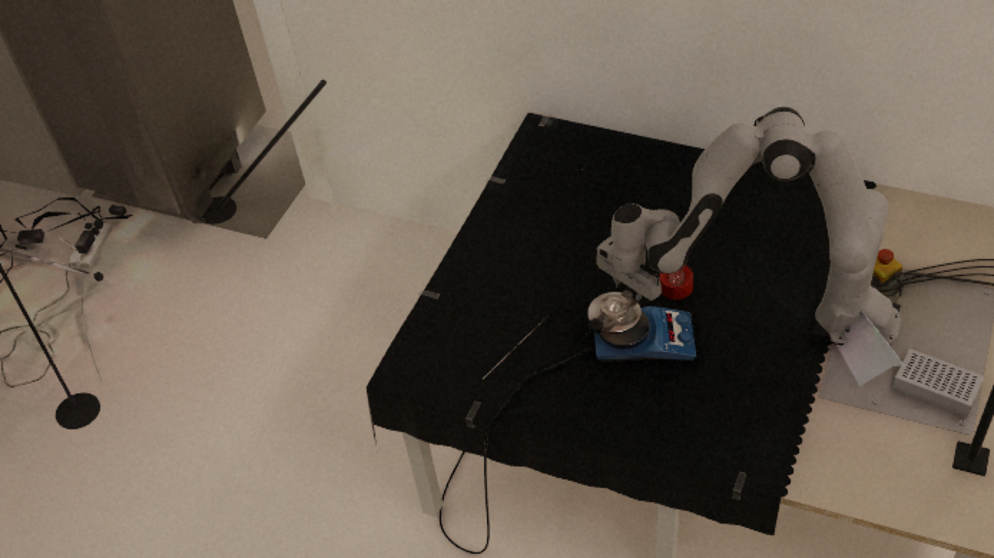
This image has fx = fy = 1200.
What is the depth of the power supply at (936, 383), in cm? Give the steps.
True span ≈ 12.1 cm
Edges: (929, 403), (945, 362)
Span in the image = √((945 − 929)² + (403 − 362)²) = 44 px
Depth = focal length × true span / span in the image = 1200 × 12.1 / 44 = 330.0 cm
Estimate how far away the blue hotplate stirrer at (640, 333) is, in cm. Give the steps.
True span ≈ 28.8 cm
Edges: (587, 335), (693, 332)
Span in the image = √((693 − 587)² + (335 − 332)²) = 106 px
Depth = focal length × true span / span in the image = 1200 × 28.8 / 106 = 326.0 cm
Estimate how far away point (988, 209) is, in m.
3.550
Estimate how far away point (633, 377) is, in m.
3.221
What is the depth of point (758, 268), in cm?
344.9
